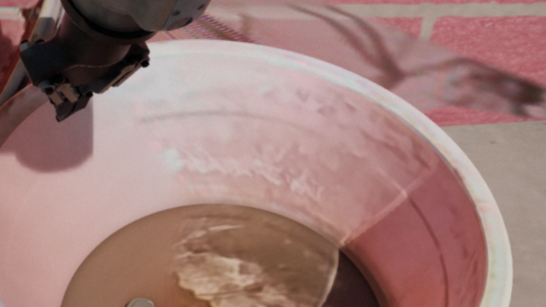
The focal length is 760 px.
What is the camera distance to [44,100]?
0.722 m

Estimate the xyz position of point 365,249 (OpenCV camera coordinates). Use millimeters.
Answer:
(103, 107, 844)

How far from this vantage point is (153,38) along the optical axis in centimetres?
87.4

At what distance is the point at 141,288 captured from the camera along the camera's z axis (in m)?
0.790

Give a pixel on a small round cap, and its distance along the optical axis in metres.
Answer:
[138,306], 0.766 metres

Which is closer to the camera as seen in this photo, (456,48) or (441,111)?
(456,48)

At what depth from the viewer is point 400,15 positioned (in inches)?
37.04

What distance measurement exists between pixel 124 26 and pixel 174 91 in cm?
34.3

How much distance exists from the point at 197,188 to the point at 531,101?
528mm

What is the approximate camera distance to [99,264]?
2.642 ft

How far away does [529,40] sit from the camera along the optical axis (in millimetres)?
1024

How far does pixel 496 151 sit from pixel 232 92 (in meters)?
0.429

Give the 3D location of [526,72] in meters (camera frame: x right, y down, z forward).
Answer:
(0.356, -0.114, 1.062)

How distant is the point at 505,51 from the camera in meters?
1.025

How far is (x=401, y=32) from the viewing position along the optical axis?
0.959 meters

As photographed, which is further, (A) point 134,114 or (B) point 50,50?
(A) point 134,114

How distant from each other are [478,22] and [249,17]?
0.307 metres

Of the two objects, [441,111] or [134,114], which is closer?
[134,114]
